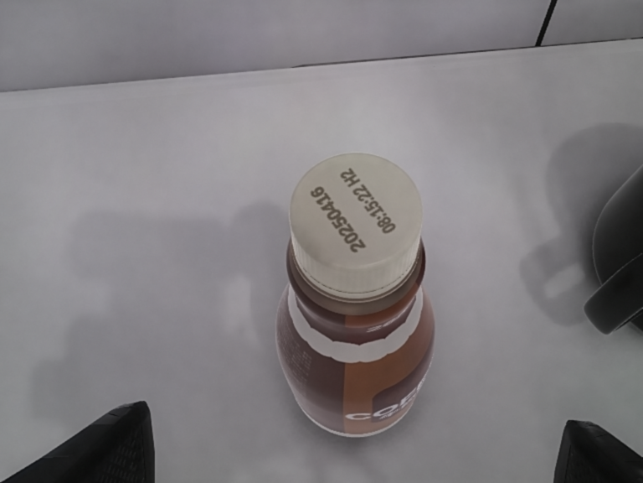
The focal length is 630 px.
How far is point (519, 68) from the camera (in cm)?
36.6
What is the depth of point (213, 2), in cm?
32.7
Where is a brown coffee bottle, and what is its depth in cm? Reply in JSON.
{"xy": [330, 356], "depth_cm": 19.1}
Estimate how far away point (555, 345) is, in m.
0.297
